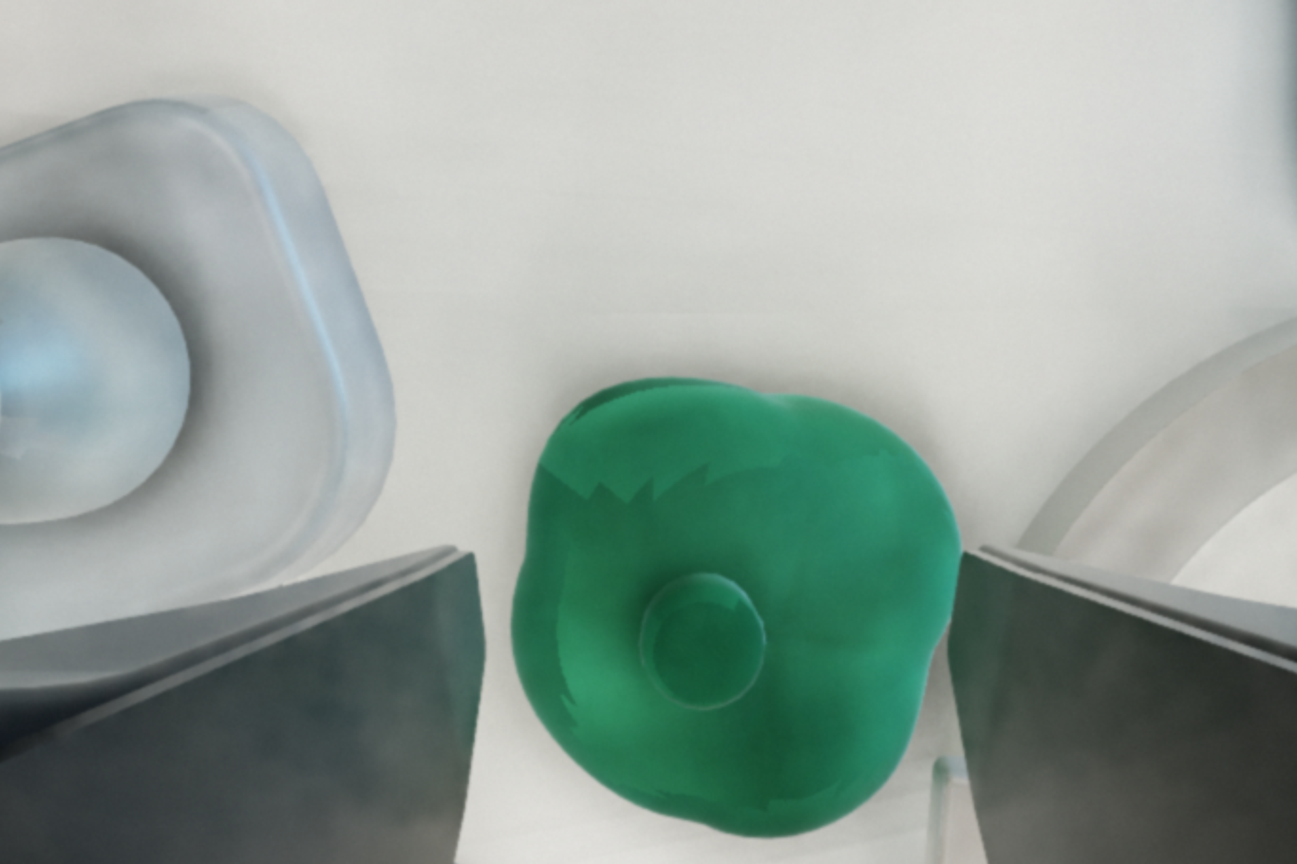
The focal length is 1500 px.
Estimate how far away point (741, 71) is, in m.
0.181
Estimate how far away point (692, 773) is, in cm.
15.4
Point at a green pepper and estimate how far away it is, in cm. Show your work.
Position in the image: (815, 553)
Edges: (696, 822), (767, 393)
Span in pixels = sqrt((767 - 696)**2 + (822 - 393)**2) = 435 px
Actual span ~ 4.6 cm
Distance = focal length * actual span / span in pixels = 1500 * 4.6 / 435 = 15.9 cm
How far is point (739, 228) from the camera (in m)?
0.182
